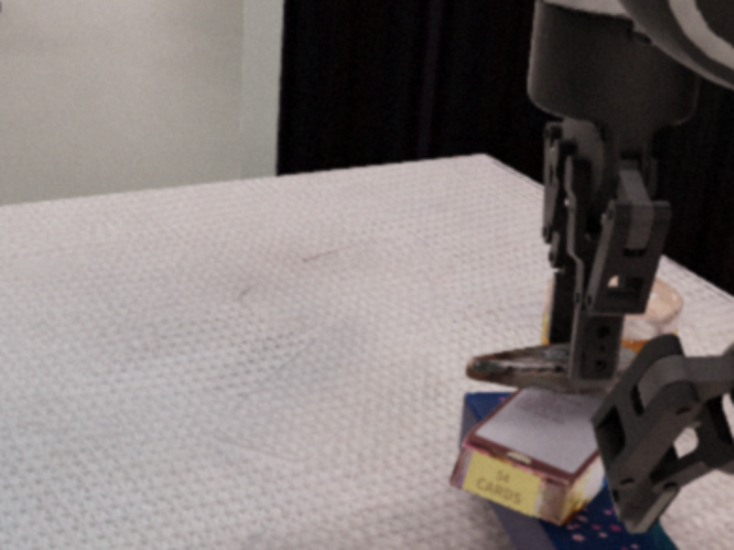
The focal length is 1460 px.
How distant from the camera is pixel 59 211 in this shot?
107.6cm

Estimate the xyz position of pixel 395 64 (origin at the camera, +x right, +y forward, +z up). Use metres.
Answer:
(0.025, 1.296, 0.187)

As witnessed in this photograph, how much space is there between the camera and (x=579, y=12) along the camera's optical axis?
0.60 metres

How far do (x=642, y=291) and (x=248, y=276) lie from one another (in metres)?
0.42

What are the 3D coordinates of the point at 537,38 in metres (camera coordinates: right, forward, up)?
(0.073, 0.621, 0.102)

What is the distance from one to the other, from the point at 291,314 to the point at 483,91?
40.2 centimetres

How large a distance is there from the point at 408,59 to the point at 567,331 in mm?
629

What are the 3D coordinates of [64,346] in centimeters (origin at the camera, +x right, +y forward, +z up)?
(-17.5, 87.2, -4.1)

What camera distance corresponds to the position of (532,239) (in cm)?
108.4

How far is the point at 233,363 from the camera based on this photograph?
86.4 centimetres

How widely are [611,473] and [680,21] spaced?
198 millimetres

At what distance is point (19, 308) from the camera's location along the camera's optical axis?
0.92 metres

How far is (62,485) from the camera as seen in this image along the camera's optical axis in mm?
730

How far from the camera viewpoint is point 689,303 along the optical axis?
989 millimetres

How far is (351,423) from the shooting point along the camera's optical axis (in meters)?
0.80

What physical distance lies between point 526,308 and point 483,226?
15.4cm

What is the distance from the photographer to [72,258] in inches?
39.22

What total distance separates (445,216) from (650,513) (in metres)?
0.62
